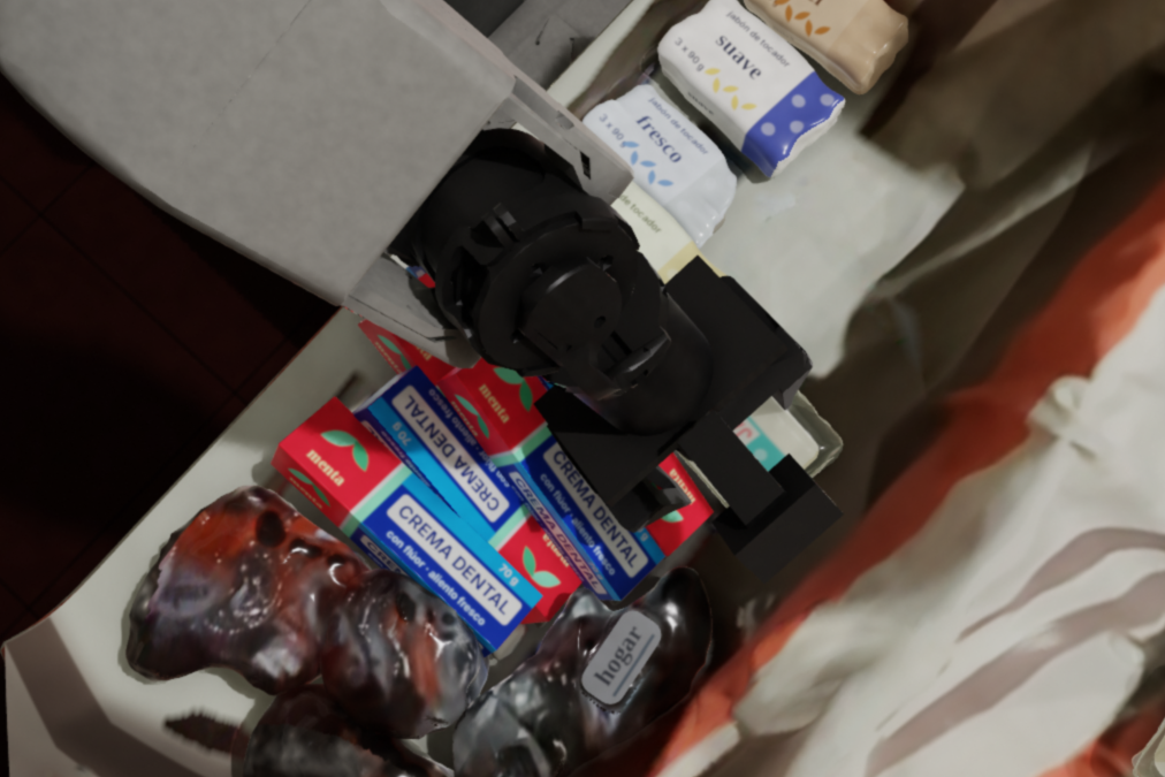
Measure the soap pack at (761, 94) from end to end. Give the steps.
Real size: about 9.7 cm
Edges: (685, 18), (811, 144)
Size in pixels = sqrt((811 - 685)^2 + (144 - 18)^2) = 178 px
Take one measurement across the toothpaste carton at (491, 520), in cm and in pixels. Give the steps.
Real size: about 14.3 cm
Edges: (383, 386), (560, 606)
Size in pixels = sqrt((560 - 383)^2 + (606 - 386)^2) = 282 px
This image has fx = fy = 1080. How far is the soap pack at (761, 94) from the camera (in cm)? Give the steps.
Distance from the camera = focal length * real size / size in pixels = 1080 * 9.7 / 178 = 58.9 cm
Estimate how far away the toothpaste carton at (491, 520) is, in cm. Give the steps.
Distance from the camera = focal length * real size / size in pixels = 1080 * 14.3 / 282 = 54.8 cm
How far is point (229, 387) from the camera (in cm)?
114.8
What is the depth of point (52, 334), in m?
1.158
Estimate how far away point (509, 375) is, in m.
0.529
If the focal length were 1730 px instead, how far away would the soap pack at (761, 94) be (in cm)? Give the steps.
Distance from the camera = focal length * real size / size in pixels = 1730 * 9.7 / 178 = 94.3 cm
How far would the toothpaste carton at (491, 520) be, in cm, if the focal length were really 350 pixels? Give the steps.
Distance from the camera = focal length * real size / size in pixels = 350 * 14.3 / 282 = 17.7 cm
